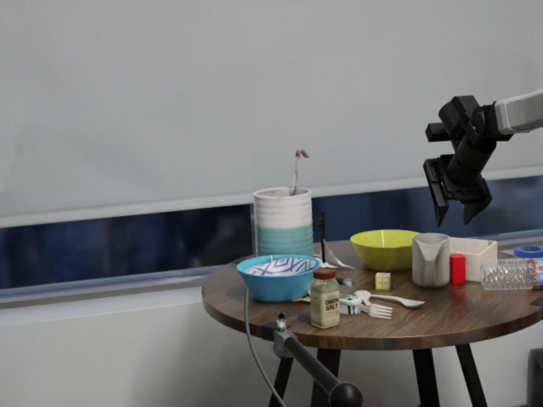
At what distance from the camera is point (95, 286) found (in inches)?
103.16

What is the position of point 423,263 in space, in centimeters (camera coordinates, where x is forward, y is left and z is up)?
(184.1, -31.9, -12.7)

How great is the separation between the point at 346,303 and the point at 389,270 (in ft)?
1.062

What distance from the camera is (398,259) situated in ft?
6.446

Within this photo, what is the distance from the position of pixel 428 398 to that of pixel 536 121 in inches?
42.69

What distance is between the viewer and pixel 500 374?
280.2cm

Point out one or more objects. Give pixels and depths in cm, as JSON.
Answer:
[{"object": "seasoning jar", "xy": [330, 290], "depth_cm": 161.0}, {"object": "blue bowl", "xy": [270, 285], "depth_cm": 175.9}, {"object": "yellow bowl", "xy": [395, 248], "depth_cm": 194.5}, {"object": "white mug", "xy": [436, 257], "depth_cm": 183.2}, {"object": "bent metallic strip", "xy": [298, 156], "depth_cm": 201.5}]

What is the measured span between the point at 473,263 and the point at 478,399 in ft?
0.936

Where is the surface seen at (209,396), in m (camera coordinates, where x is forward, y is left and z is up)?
(2.550, 0.181, -0.565)

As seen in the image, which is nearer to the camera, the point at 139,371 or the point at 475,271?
the point at 475,271

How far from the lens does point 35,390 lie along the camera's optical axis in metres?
2.410

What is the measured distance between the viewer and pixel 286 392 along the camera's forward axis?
261.4 centimetres

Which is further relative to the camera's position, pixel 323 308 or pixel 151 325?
pixel 151 325

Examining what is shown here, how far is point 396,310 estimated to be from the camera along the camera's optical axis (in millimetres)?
1711

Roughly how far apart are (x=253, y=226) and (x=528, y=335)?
0.950m

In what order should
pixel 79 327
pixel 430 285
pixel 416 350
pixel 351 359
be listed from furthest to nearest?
1. pixel 351 359
2. pixel 79 327
3. pixel 416 350
4. pixel 430 285

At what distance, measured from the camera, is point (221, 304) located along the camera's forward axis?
1793 millimetres

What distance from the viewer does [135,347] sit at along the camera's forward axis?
2.465 metres
